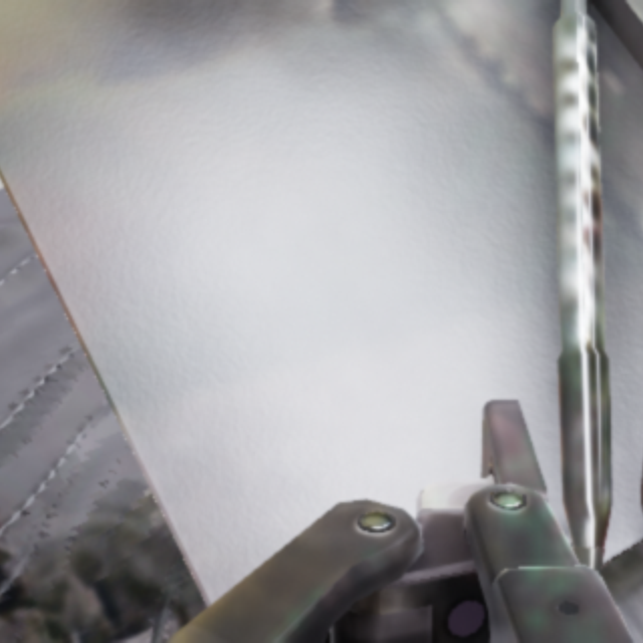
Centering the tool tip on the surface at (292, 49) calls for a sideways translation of 0.064 metres to the left.
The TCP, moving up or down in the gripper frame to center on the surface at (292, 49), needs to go 0.071 metres up.
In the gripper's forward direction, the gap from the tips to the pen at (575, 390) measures 0.019 metres.
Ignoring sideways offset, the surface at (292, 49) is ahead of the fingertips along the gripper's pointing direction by 0.079 metres.
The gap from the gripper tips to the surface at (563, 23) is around 0.103 metres.
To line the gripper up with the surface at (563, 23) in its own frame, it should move 0.002 metres to the right and 0.077 metres up.
